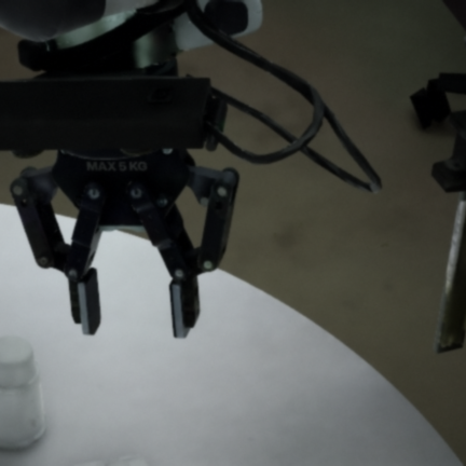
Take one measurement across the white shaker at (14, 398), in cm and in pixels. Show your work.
True size ≈ 7.8 cm
Edges: (11, 335), (17, 448)
Apparent size = sqrt((17 - 11)^2 + (448 - 335)^2) = 113 px
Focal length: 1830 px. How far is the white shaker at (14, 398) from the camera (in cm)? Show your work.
Distance from the camera = focal length * true size / apparent size = 1830 * 7.8 / 113 = 126.3 cm
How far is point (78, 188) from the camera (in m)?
1.081
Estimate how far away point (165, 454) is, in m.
1.207
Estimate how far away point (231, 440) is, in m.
1.217
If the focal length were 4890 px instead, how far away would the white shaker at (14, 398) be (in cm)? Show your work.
Distance from the camera = focal length * true size / apparent size = 4890 * 7.8 / 113 = 337.5 cm
